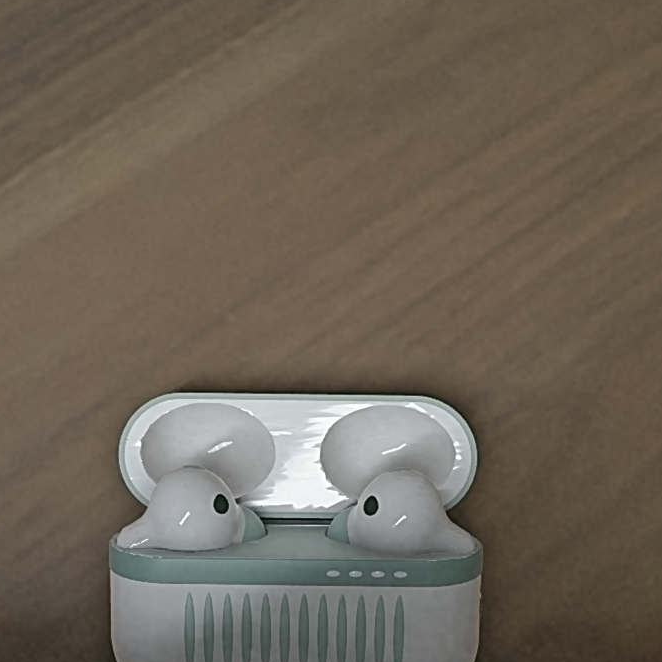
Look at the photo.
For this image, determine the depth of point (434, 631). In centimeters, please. 22.6 cm.
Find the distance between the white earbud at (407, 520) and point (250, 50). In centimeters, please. 10.4 cm.
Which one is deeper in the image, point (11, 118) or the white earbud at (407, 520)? Point (11, 118).
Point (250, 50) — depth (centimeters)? 28.2 cm.
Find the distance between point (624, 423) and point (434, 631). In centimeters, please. 5.9 cm.
